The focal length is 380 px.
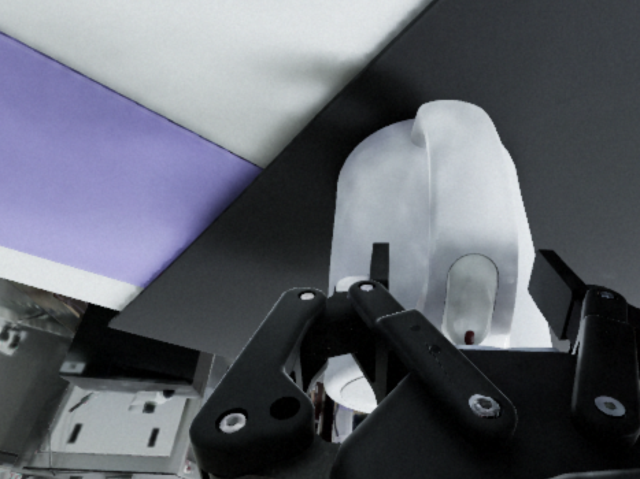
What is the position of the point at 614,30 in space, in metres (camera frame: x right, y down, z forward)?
(0.155, -0.108, 0.181)

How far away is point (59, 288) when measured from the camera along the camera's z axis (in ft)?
1.687

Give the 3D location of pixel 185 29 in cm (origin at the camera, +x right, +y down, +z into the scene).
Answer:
(-6.9, -11.3, 23.5)

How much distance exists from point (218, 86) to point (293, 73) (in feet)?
0.163

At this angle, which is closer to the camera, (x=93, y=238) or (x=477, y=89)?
(x=477, y=89)

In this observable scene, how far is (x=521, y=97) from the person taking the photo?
0.218 metres

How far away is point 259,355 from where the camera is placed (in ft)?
0.308

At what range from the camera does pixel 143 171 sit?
1.076 feet

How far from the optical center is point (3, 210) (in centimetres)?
39.2

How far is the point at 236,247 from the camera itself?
38.0 centimetres

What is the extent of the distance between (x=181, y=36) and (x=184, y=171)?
0.349ft

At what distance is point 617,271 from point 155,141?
432 millimetres

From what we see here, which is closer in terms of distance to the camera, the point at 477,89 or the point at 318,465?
the point at 318,465

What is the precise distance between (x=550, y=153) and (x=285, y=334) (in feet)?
0.783

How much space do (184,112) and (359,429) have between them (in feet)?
0.841

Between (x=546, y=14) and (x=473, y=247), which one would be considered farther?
(x=546, y=14)

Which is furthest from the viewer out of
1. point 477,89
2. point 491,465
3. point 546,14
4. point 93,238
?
point 93,238

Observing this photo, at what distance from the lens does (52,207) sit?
1.246 feet

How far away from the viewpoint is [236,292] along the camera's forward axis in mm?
454

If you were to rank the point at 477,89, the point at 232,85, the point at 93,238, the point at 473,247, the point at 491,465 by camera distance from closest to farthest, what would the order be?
1. the point at 491,465
2. the point at 473,247
3. the point at 477,89
4. the point at 232,85
5. the point at 93,238

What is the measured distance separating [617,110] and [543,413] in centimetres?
23.1

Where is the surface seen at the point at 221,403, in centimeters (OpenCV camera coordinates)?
(-1.9, 3.4, 8.1)

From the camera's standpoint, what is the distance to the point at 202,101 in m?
0.271
